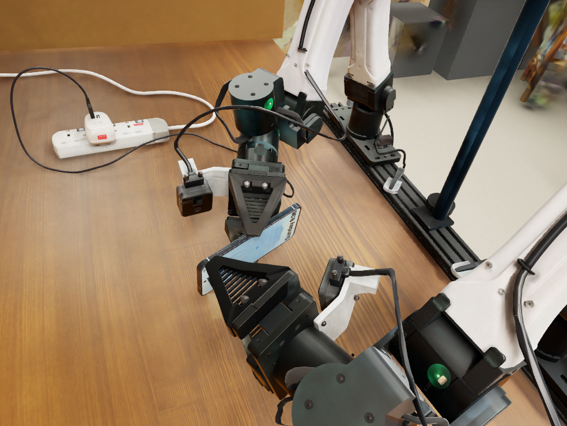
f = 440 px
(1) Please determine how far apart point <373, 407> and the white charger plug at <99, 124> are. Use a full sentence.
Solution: The vector from point <373, 407> to the white charger plug at <99, 124> has a length of 71.5 cm.
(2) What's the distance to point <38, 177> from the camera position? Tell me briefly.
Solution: Point <38, 177> appears at a camera distance of 76.7 cm.
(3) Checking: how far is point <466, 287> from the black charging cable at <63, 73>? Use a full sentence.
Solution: The distance of point <466, 287> from the black charging cable at <63, 73> is about 70.4 cm.
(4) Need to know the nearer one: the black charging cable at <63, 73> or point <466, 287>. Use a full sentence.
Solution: In the depth comparison of the black charging cable at <63, 73> and point <466, 287>, the closer one is point <466, 287>.
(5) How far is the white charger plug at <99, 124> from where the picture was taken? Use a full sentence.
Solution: The camera sees the white charger plug at <99, 124> at a depth of 79.6 cm.
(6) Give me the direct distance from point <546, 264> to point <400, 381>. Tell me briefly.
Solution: Going straight from point <546, 264> to point <400, 381> covers 11.9 cm.
